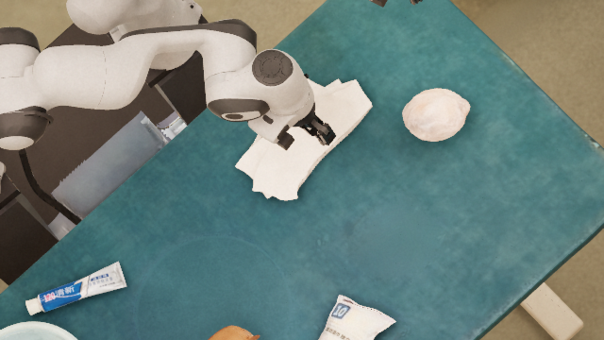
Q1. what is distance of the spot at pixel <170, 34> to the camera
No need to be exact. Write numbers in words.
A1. four hundred twenty-one centimetres

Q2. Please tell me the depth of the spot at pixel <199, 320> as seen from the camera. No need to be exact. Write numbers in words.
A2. four hundred fifty-six centimetres

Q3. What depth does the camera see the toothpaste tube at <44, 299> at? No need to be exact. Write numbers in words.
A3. four hundred fifty-nine centimetres

